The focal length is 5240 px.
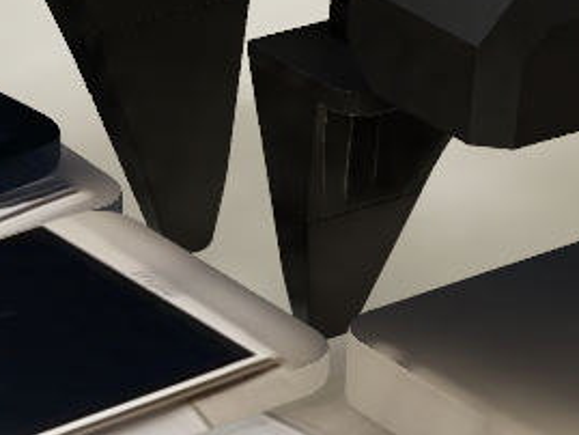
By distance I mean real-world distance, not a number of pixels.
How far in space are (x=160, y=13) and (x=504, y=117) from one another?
0.398ft

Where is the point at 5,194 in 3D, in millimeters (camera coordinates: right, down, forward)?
(-55, -4, 1019)

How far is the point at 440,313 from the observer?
3.167ft

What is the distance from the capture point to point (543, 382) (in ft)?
3.095

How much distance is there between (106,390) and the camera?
949mm

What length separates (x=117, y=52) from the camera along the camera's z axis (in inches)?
38.95

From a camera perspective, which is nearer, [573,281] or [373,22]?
[373,22]

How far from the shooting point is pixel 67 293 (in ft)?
3.223

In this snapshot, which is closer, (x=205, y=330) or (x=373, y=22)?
(x=373, y=22)

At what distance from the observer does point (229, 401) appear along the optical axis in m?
0.953

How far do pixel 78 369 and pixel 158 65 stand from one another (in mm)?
71

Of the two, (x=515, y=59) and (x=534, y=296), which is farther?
(x=534, y=296)

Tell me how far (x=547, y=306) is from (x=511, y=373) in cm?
2.7

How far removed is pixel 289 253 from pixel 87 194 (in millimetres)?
65

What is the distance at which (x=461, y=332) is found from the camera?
3.146 feet

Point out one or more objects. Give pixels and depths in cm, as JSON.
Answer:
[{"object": "white phone", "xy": [145, 341], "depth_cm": 96.7}]

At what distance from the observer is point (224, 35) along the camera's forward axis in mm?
1006

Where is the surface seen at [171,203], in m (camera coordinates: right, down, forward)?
(-0.023, -0.003, 1.008)
